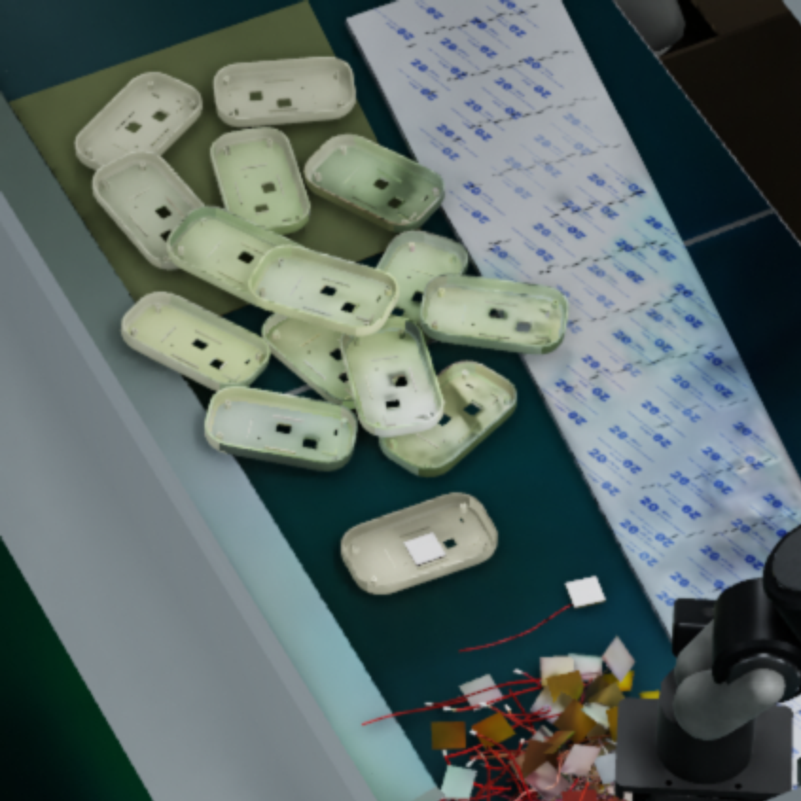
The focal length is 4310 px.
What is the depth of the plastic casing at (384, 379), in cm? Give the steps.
Real size: about 6.0 cm
Endpoints: (350, 389), (433, 366)
Size in the image = sqrt((433 - 350)^2 + (389 - 366)^2) = 86 px
Depth = focal length * real size / size in the image = 4310 * 6.0 / 86 = 300.7 cm
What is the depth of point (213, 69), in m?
3.048
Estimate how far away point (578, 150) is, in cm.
299.6
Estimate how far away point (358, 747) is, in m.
2.661
